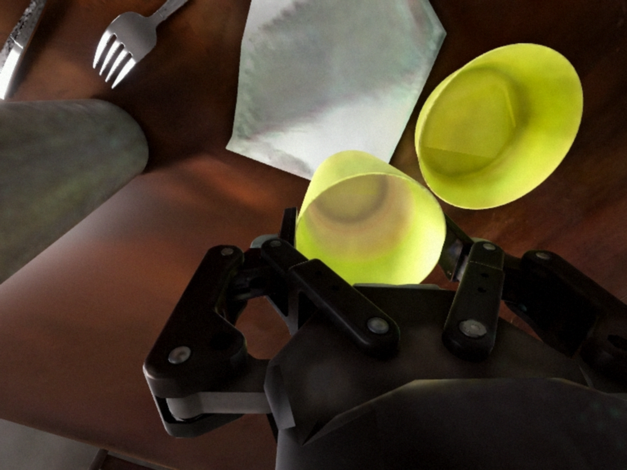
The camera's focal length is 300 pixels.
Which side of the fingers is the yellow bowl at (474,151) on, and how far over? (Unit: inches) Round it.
Right 5 inches
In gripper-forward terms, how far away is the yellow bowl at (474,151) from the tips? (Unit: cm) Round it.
12 centimetres
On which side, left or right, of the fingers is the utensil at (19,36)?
Left
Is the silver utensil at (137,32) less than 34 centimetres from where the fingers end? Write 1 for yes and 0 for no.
1
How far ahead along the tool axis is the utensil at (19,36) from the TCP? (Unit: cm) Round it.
11 centimetres
